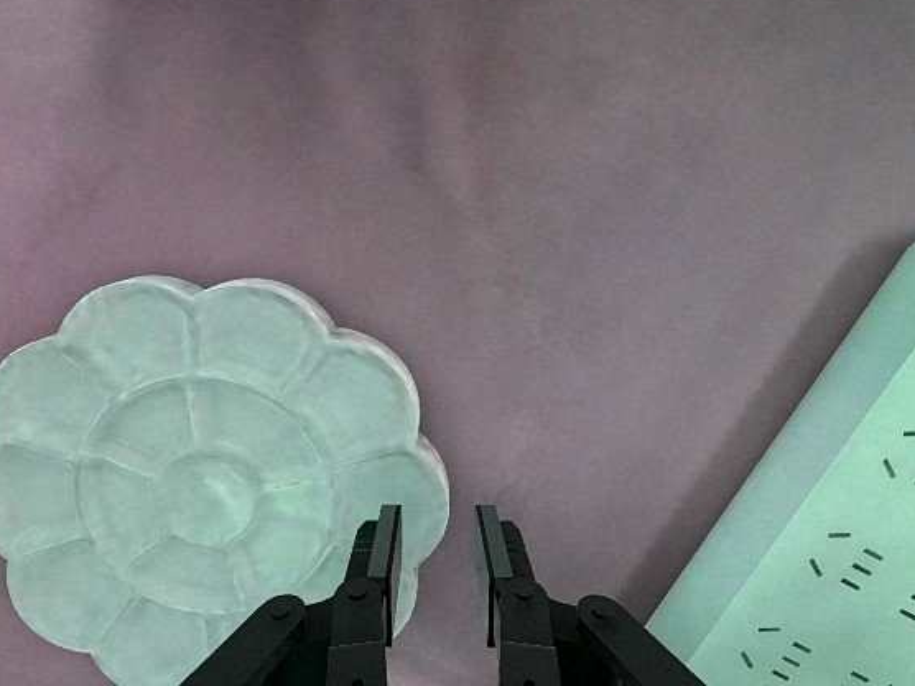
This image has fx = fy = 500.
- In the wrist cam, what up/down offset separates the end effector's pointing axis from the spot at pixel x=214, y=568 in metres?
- 0.030 m down
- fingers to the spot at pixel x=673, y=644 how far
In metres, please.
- 0.103 m
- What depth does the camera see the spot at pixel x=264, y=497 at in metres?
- 0.190 m
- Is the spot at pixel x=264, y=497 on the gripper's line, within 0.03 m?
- no
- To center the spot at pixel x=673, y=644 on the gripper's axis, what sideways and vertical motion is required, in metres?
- 0.089 m right, 0.052 m down
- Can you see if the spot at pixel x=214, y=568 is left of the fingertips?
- yes
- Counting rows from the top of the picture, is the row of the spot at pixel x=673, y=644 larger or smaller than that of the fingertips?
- larger
